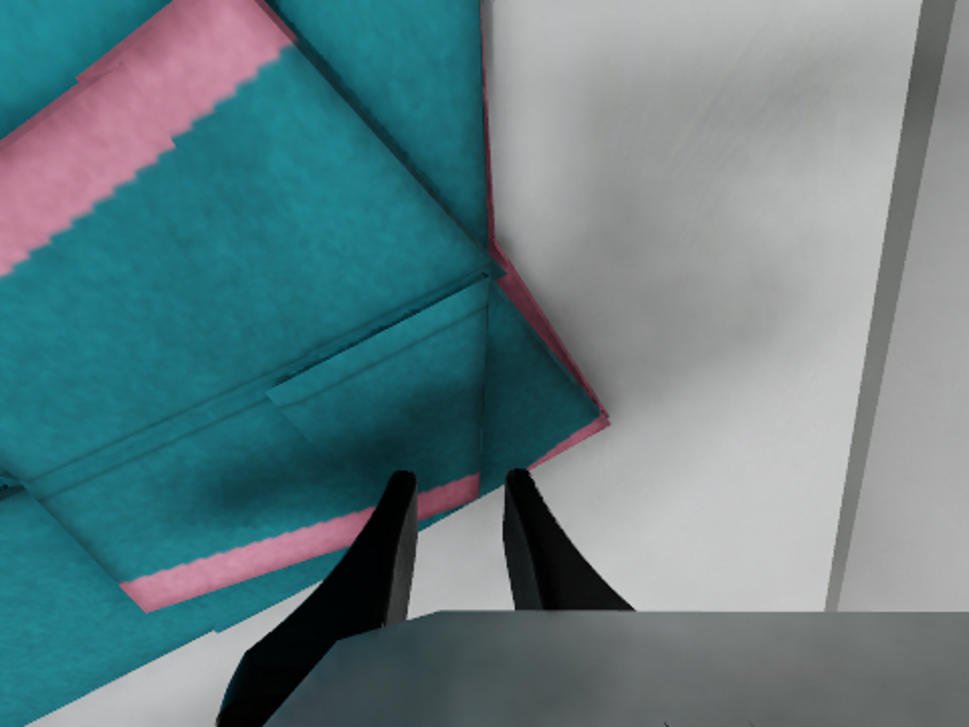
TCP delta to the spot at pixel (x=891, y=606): right by 25.8 centimetres / down by 18.4 centimetres / forward by 10.3 centimetres
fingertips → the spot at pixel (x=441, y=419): 2.1 centimetres
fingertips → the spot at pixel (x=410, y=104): 9.7 centimetres
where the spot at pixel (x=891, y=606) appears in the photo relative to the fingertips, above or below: below
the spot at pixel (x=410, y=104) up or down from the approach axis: up
